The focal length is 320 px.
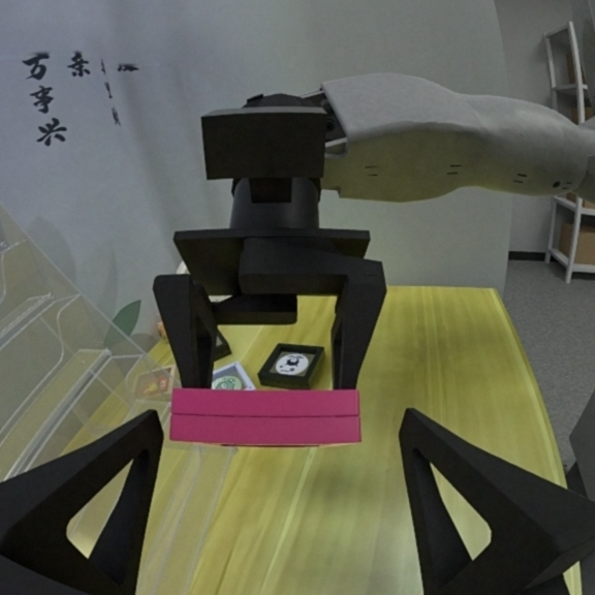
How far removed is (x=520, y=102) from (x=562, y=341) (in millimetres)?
1726

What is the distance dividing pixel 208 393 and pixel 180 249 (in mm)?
92

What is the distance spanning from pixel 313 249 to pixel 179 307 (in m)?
0.071

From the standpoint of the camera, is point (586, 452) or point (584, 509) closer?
point (584, 509)

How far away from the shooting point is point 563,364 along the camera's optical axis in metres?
1.209

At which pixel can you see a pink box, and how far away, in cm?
[329,423], 10.4 cm

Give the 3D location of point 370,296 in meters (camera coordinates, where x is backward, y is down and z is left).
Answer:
(-0.149, -0.001, -0.034)

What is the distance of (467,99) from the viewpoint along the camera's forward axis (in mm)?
223

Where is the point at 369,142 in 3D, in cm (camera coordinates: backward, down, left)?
(-20.5, -10.9, -4.9)

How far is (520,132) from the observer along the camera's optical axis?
212 mm

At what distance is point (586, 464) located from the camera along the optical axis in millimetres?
244

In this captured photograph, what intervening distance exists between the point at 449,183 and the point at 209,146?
0.744ft

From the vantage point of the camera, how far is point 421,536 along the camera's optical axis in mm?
76

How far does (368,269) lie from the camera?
15.5cm

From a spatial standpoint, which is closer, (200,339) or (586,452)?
(200,339)

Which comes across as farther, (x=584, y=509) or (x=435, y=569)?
(x=435, y=569)

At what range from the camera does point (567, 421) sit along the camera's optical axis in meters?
0.928

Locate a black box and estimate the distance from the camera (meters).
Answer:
[279,372], 0.398 meters

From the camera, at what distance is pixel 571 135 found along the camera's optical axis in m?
0.213
